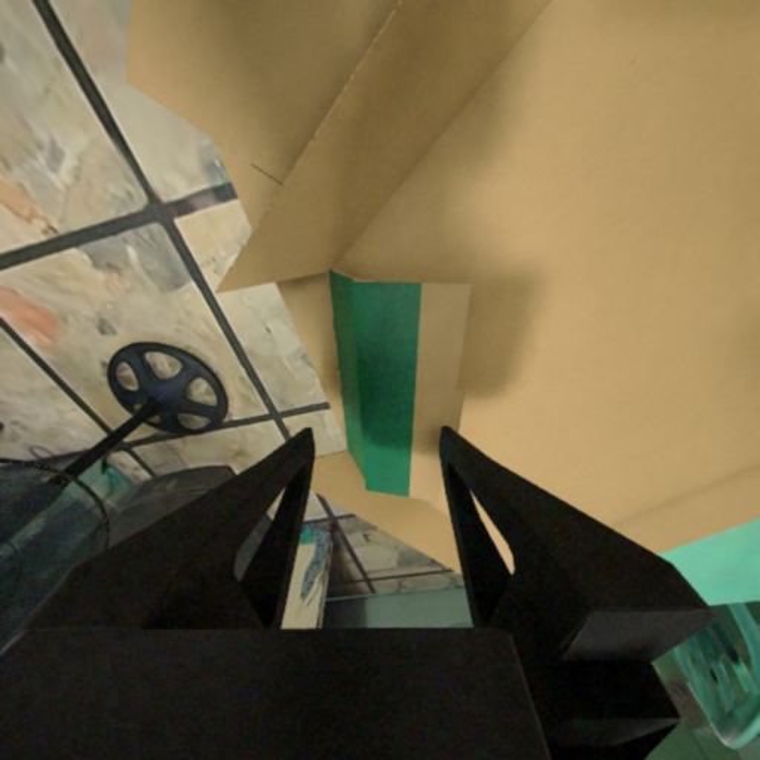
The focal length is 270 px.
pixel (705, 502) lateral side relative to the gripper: right
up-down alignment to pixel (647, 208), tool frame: 88 mm up
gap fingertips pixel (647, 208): 155 mm
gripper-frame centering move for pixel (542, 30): 57 mm right; 139 mm up
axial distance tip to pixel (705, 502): 43 mm
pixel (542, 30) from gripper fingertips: 157 mm
